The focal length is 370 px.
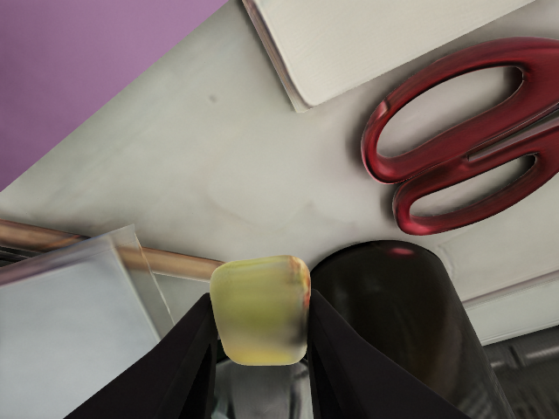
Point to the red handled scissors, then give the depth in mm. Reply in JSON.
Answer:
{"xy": [439, 170], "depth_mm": 146}

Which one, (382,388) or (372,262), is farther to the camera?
(372,262)

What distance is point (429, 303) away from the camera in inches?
6.04

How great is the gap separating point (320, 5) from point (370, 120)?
0.043 meters

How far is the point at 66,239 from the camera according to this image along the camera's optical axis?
0.535 feet

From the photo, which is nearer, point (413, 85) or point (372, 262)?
point (413, 85)

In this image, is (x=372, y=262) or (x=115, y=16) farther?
(x=372, y=262)

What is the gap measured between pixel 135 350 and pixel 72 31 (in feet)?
0.466

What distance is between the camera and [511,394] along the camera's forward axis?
0.240 meters

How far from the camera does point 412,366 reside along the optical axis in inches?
5.25

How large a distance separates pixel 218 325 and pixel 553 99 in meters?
0.132

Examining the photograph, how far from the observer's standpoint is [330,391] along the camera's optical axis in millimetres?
94

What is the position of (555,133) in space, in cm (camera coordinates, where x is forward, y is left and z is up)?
(13.4, -10.1, 2.8)

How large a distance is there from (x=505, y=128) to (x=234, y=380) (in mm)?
206

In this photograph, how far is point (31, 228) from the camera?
0.161 m

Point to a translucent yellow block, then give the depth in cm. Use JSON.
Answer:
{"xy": [270, 328], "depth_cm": 10.4}

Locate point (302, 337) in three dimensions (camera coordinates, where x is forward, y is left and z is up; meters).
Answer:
(0.108, -0.007, -0.038)

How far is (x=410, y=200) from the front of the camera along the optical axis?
154 millimetres

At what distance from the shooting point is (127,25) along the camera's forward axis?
9.2cm
